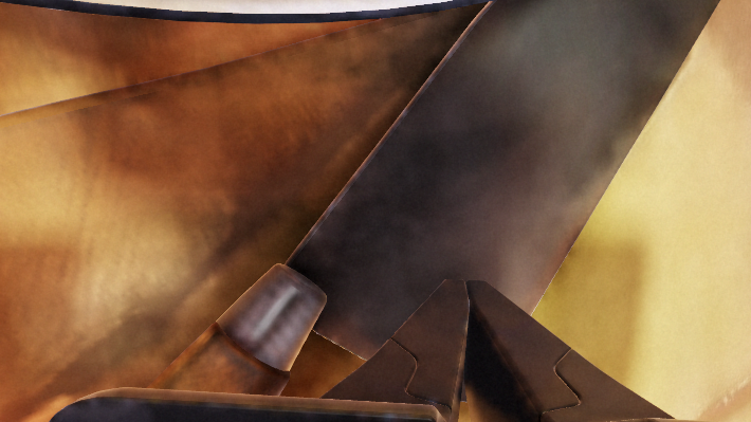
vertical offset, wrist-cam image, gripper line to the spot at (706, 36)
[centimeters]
5 up

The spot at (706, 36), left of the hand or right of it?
right

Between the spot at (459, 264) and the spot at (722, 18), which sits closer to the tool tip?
spot at (459, 264)

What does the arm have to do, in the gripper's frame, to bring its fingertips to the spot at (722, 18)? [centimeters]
8 right / 6 up / 9 forward

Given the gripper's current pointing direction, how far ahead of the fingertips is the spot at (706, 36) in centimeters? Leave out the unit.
8

